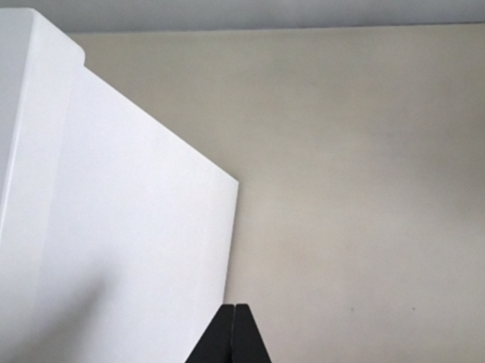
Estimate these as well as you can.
pixel 477,278 L/R of the jaws:
Right
pixel 273,269 side-to-side offset from the gripper axis:
Right 2.3 centimeters
forward TCP travel left to pixel 173,256:
7.5 centimeters
L/R of pixel 173,256 w.r.t. gripper:
Left
forward gap from the fingertips along the gripper's axis to pixel 477,278:
13.3 centimeters
